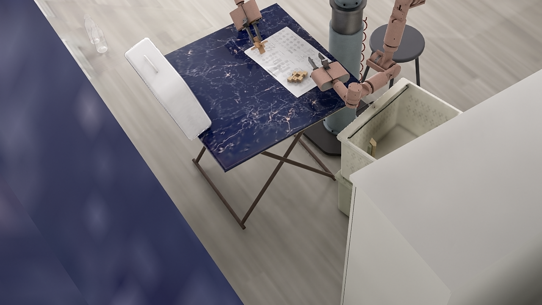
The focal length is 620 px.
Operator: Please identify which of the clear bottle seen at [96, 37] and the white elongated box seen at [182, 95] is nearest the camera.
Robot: The white elongated box
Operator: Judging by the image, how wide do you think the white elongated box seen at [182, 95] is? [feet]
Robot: 0.4 ft
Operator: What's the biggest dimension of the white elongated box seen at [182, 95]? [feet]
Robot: 1.6 ft
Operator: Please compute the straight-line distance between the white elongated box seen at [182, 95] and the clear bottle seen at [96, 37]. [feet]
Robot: 6.2 ft
